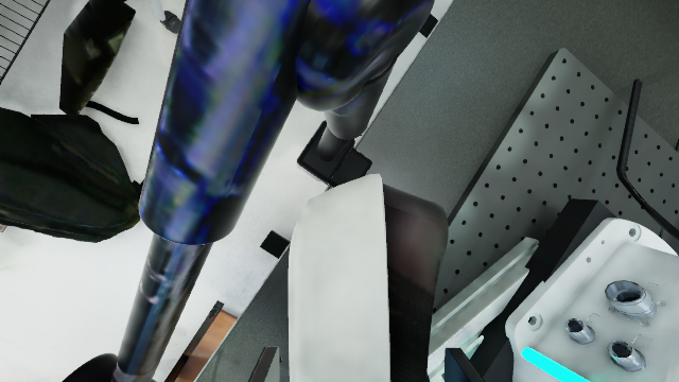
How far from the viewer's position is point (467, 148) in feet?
1.005

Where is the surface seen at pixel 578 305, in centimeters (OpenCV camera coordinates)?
(21.3, 10.1, 23.2)

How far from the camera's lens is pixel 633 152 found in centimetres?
33.1

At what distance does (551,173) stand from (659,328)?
0.176m

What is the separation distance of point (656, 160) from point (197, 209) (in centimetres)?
52.3

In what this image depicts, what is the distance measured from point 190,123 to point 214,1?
21 millimetres

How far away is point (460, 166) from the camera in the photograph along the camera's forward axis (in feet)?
1.003

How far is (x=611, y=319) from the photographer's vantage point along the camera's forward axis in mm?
208

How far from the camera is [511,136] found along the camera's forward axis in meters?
0.301

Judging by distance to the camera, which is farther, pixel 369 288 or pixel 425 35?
pixel 425 35

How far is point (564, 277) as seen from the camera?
0.784ft

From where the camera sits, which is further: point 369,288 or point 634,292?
point 634,292

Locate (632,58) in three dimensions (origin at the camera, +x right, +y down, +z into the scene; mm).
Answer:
(382, -172, 340)

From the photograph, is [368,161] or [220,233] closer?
[220,233]

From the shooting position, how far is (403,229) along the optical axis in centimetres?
14.3

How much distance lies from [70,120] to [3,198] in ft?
0.887

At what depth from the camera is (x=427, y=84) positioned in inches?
11.62
